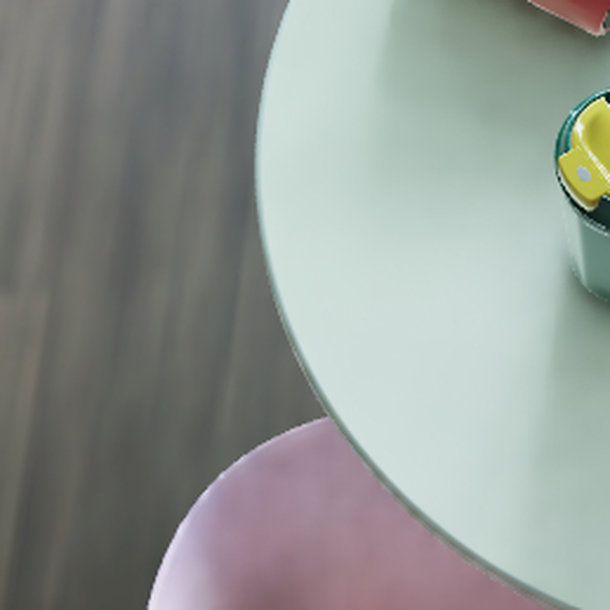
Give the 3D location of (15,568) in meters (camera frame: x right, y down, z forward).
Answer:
(-0.223, 0.203, 2.451)

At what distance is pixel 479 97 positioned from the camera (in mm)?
1824

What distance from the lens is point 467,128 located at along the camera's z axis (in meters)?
1.817

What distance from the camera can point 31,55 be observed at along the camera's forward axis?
2.623 meters

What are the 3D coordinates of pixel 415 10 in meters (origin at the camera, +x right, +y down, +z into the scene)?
(0.065, -0.173, 1.849)

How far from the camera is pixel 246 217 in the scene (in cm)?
255.4

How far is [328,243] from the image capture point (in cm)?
179.4

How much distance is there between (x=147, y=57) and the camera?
2.616 m

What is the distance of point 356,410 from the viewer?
5.754ft

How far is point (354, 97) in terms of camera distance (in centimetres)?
182.9

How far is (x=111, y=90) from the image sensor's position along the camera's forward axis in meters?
2.606
